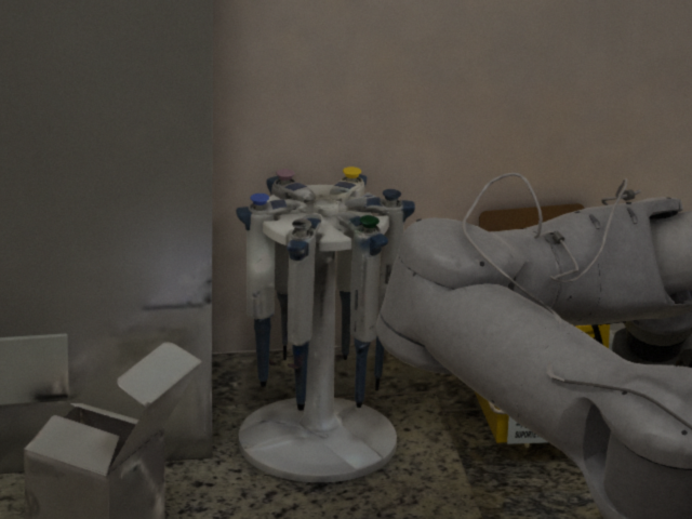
### In this picture, how far from the camera is the hanging pipette at (257, 282)?
It's about 3.21 m away.

### whether the point at (449, 490) is farther from the viewer than the point at (480, 340)
Return a boolean.
True

### please estimate depth for the open white carton at (98, 443)
The depth is 3.06 m.

### In three-dimensional space, how far apart are the hanging pipette at (257, 282) and the open white carton at (98, 443)?
~0.26 m

### need distance the point at (480, 340) to the point at (302, 279)
Estimated: 0.51 m.

### in the picture how much farther away the point at (302, 279) is than the point at (491, 302)
0.47 m behind.

### Please determine whether the point at (595, 196) is closer to the camera than the point at (636, 208). Return a boolean.
False

